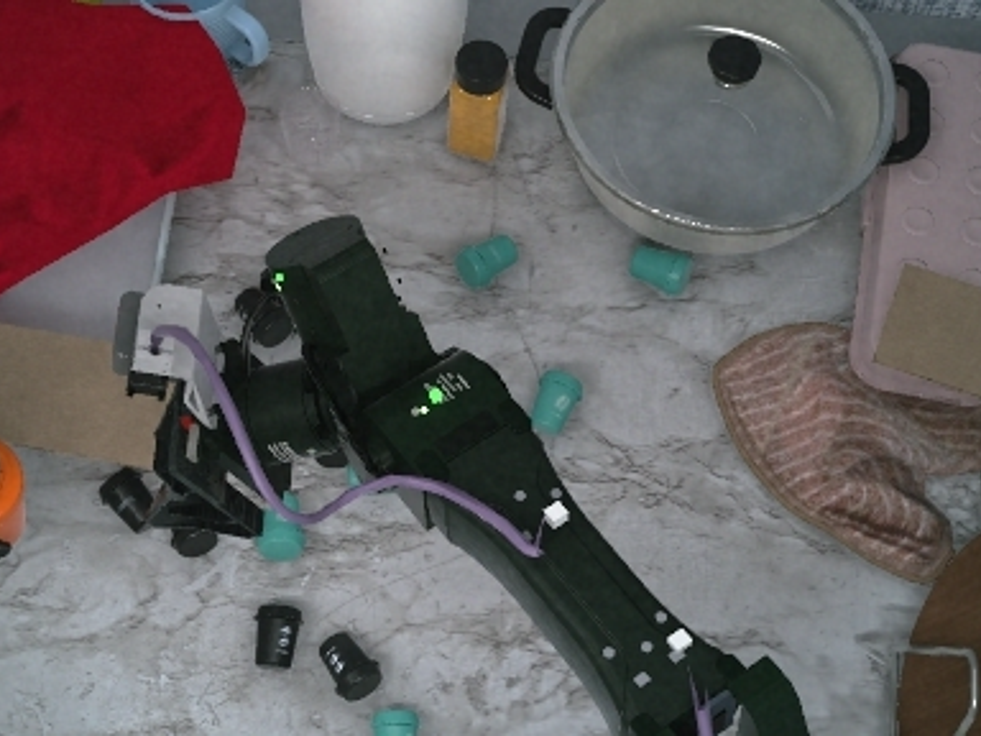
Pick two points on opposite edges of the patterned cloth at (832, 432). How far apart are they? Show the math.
Actual size ~ 18.0 cm
Opposite edges: (713, 368), (924, 481)
Size in pixels = sqrt((924 - 713)**2 + (481 - 368)**2) = 239 px
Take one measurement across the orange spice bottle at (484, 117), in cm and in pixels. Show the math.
Actual size ~ 4.4 cm
Opposite edges: (449, 115), (505, 119)
Size in pixels = sqrt((505 - 449)**2 + (119 - 115)**2) = 56 px
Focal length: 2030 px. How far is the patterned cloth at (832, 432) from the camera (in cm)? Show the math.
Distance = focal length * actual size / size in pixels = 2030 * 18.0 / 239 = 152.9 cm
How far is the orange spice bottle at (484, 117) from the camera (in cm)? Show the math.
Distance = focal length * actual size / size in pixels = 2030 * 4.4 / 56 = 159.5 cm
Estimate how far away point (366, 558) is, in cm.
148.2
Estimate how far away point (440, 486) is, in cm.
102.5
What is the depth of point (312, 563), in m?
1.478
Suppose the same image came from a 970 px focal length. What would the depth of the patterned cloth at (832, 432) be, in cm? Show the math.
Distance = focal length * actual size / size in pixels = 970 * 18.0 / 239 = 73.1 cm
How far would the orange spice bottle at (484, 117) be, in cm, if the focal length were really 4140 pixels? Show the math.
Distance = focal length * actual size / size in pixels = 4140 * 4.4 / 56 = 325.3 cm
